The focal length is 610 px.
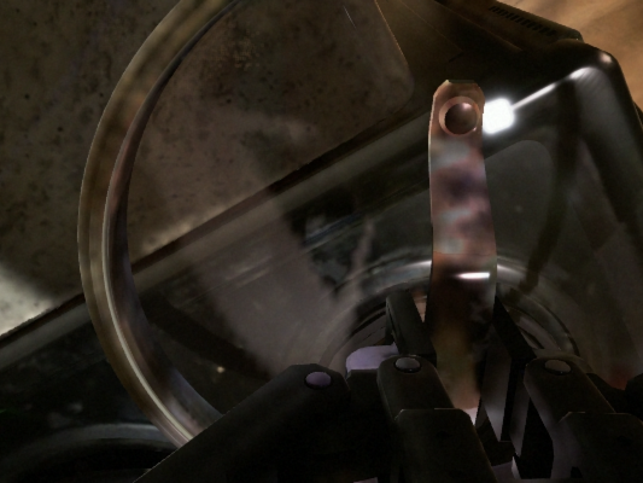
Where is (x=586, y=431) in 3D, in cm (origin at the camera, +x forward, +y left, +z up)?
(9.6, -4.2, -3.0)

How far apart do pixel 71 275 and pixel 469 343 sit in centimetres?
29.6

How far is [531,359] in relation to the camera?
5.21 inches

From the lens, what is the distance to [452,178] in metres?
0.15

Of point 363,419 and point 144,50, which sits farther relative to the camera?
point 144,50

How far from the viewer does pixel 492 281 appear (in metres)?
0.14

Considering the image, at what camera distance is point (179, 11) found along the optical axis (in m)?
0.16

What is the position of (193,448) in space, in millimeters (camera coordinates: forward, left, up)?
(97, 20, -33)

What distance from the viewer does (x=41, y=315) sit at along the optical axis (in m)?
0.39

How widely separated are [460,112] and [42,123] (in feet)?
0.86

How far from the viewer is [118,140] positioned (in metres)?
0.17

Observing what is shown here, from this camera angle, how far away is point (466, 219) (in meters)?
0.14

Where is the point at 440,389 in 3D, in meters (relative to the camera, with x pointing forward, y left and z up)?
(0.114, -0.022, -0.027)

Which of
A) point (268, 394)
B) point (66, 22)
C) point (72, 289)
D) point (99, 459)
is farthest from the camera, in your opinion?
point (99, 459)

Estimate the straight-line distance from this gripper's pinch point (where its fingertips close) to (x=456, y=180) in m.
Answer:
0.04

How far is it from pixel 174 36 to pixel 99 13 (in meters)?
0.18

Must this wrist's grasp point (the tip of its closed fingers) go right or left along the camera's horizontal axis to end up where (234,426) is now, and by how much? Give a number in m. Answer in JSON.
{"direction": "left", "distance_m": 0.047}

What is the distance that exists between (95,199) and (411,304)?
9.6 cm

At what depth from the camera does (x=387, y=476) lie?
12.4 centimetres

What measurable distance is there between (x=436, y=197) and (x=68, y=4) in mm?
246

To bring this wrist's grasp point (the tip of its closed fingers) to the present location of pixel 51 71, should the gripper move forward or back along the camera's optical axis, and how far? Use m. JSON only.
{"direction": "forward", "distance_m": 0.152}

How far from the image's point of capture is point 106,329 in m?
0.20

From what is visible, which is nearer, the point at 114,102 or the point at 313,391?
the point at 313,391

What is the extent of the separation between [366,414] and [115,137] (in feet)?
0.34

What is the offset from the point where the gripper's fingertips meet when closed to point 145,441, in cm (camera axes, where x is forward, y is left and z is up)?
(20.6, 14.0, -9.8)

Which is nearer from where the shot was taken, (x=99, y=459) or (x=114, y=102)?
(x=114, y=102)

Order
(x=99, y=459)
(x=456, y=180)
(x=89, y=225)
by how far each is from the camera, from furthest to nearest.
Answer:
(x=99, y=459) → (x=89, y=225) → (x=456, y=180)
